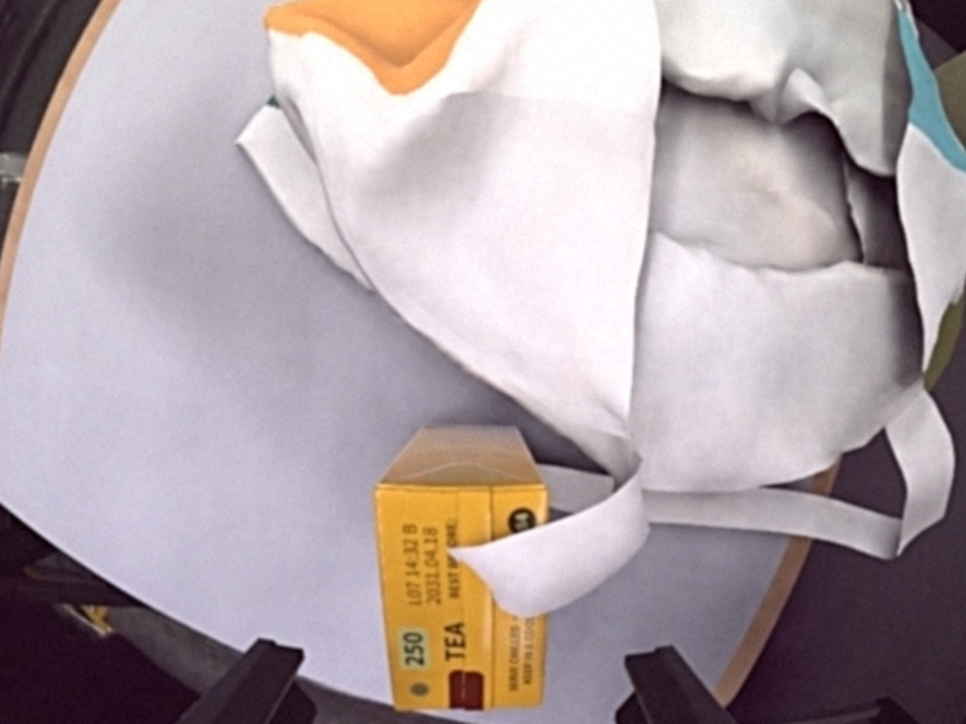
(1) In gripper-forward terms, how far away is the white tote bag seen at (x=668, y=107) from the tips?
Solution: Around 4.0 inches.
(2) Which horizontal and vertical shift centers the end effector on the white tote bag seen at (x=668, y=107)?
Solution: 3.7 inches to the right, then 7.8 inches up.
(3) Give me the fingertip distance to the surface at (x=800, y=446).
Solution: Around 5.9 inches.
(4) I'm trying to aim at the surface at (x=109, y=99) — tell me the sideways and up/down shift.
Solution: 9.1 inches to the left, then 9.4 inches up.
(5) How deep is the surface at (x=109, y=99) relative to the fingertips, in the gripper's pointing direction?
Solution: Around 4.0 inches.
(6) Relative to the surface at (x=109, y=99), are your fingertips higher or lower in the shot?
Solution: Lower.
